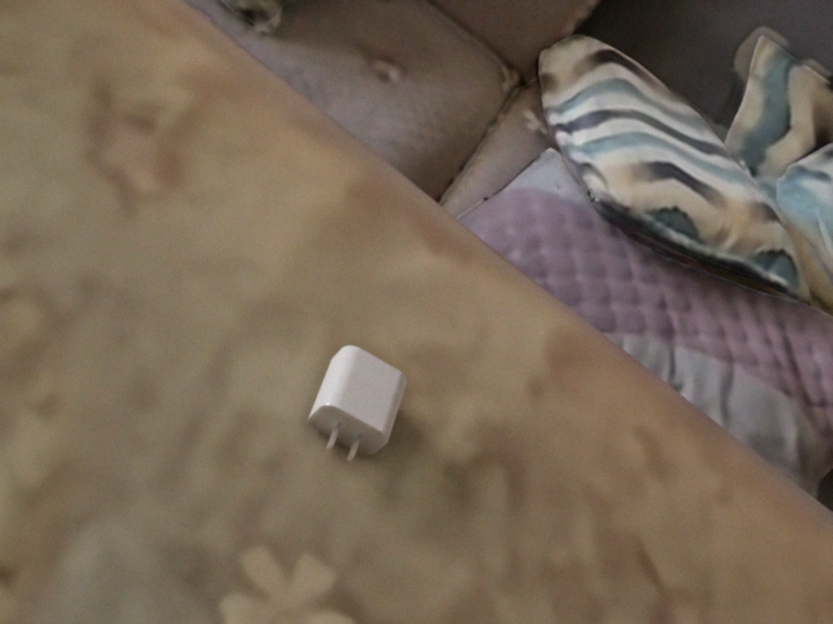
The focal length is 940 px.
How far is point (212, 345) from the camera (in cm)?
50.7
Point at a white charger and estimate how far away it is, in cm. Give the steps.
Pixel: (368, 387)
Endpoints: (342, 443), (376, 357)
Size in the image = sqrt((376 - 342)**2 + (443 - 357)**2) = 92 px
Actual size ~ 5.0 cm
Depth = focal length * actual size / size in the image = 940 * 5.0 / 92 = 51.1 cm
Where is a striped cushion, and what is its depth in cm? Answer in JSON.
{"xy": [607, 144], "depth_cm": 118.6}
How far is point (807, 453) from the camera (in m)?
1.07
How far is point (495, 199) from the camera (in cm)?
120.7
